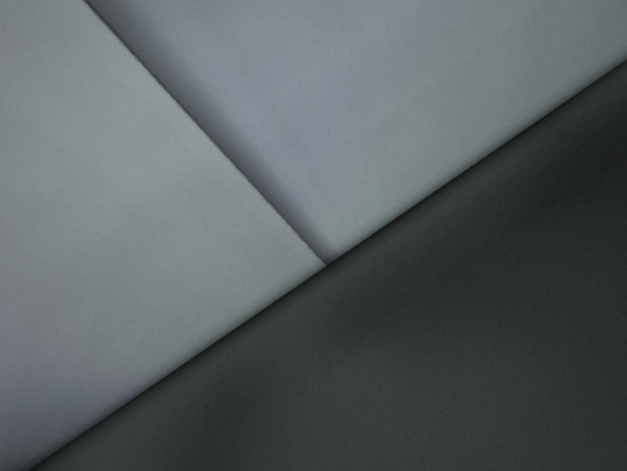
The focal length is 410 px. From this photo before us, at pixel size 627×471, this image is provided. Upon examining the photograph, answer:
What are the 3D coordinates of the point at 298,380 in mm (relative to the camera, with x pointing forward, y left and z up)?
(324, 11, -113)

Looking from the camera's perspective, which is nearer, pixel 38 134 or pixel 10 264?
pixel 38 134

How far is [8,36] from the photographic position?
0.521 feet

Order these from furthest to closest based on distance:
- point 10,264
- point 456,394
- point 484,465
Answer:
point 456,394 → point 484,465 → point 10,264

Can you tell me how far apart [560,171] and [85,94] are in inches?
12.72

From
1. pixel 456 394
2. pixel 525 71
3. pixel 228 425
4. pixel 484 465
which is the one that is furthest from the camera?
pixel 228 425

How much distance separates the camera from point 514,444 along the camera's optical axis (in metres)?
0.251

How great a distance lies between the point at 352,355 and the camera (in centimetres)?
31.7

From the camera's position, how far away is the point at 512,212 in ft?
1.047

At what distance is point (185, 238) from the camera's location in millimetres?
271

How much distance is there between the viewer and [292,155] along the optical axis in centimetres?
26.1

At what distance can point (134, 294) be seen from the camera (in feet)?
0.943

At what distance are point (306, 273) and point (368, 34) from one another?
0.200 meters

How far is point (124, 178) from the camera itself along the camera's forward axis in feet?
0.729

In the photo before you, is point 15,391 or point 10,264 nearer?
point 10,264

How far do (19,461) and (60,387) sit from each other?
116 mm

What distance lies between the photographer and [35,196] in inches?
8.20

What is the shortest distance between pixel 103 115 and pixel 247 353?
228 mm

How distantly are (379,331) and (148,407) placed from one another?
0.219 m

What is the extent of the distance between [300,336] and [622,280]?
0.229 meters

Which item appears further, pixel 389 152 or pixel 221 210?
pixel 389 152

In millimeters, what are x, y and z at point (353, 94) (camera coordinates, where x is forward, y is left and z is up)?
(248, -24, 85)

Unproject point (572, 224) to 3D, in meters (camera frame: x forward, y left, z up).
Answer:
(0.297, -0.186, 0.008)
